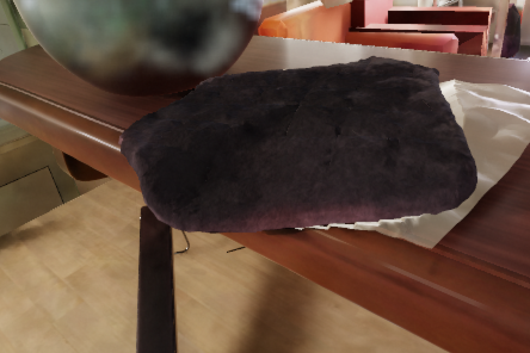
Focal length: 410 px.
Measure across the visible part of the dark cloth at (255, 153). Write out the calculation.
Physical span ≈ 16.2 cm
Edge pixels: (133, 168), (461, 128)
Span in the image = √((461 - 133)² + (168 - 128)²) = 330 px
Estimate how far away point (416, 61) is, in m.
0.358
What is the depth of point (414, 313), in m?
0.159
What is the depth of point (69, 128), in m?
0.316
